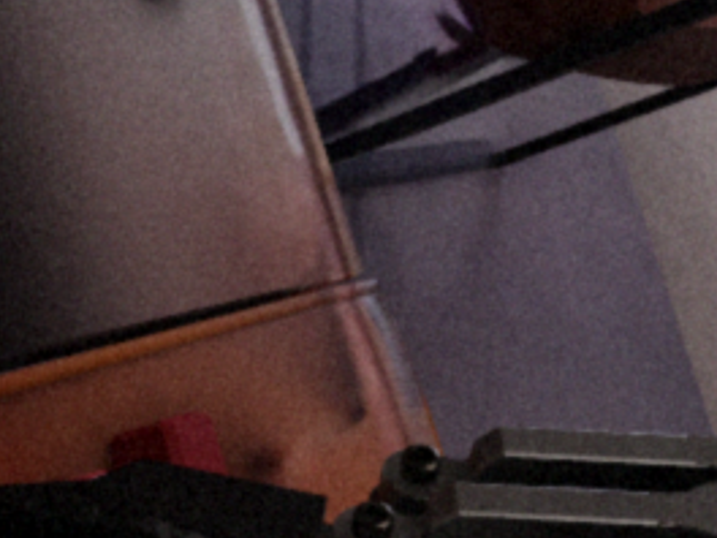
The camera's distance to point x=199, y=455 comes out to thirty-eight centimetres.
Point x=207, y=506 appears at a camera distance of twenty-two centimetres.
Relative to the camera, point x=691, y=487 sits at a depth of twenty-two centimetres.
